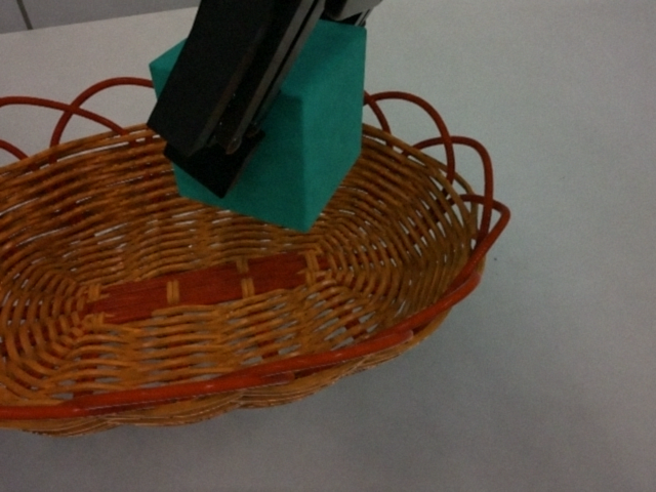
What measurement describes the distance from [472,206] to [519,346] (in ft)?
0.36

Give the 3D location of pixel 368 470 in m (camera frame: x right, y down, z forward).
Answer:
(0.015, 0.086, 0.208)

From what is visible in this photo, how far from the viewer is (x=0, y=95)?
0.39 meters

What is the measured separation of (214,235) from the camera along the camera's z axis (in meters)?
0.19

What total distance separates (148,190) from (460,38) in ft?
1.15

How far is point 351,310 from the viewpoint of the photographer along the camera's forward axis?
0.552 ft

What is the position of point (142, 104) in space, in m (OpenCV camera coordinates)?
(-0.129, -0.099, 0.381)

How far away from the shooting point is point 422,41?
0.45m

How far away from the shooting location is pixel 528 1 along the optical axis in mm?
512

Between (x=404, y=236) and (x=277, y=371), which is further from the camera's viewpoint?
(x=404, y=236)

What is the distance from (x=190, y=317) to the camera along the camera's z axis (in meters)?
0.16

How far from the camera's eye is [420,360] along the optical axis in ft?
0.80

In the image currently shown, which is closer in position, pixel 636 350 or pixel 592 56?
pixel 636 350

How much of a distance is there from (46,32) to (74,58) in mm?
57

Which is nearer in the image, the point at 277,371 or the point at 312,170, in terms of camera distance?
the point at 277,371

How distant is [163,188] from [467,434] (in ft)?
0.50

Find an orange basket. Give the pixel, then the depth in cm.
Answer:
[68, 321], 16.3 cm

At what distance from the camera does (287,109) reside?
118 millimetres
